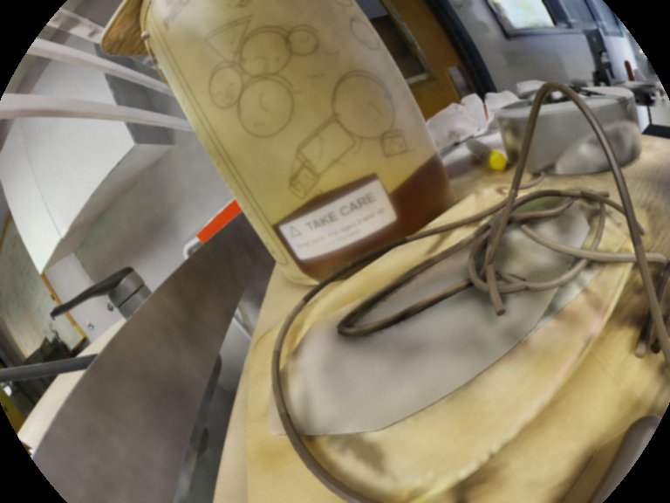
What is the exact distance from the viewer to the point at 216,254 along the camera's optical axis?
0.330 metres

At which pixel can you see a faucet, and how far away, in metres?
(79, 366), 0.123 metres

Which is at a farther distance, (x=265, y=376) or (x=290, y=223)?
(x=290, y=223)

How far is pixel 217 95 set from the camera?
12.1 centimetres

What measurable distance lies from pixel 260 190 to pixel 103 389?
168 mm

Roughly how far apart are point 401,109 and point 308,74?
0.062 meters

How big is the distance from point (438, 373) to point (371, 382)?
23 millimetres

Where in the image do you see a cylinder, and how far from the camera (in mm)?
[492,160], 182 mm

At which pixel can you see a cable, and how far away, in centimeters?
[481,285], 7.8 centimeters

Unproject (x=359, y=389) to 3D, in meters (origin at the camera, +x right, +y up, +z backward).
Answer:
(0.008, -0.046, -0.075)

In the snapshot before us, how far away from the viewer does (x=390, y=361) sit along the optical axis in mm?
80

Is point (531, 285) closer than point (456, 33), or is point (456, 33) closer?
point (531, 285)

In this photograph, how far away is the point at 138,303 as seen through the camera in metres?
0.194

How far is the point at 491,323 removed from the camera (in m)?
0.069

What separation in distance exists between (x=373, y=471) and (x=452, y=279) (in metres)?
0.078

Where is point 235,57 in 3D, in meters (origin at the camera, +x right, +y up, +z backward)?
(-0.056, 0.110, -0.106)

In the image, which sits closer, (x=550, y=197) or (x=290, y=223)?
(x=550, y=197)

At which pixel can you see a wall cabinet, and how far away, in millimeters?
(48, 235), 613 millimeters

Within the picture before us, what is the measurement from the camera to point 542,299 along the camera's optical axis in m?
0.063

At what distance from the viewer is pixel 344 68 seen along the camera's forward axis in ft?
0.383

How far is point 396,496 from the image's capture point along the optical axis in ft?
0.131
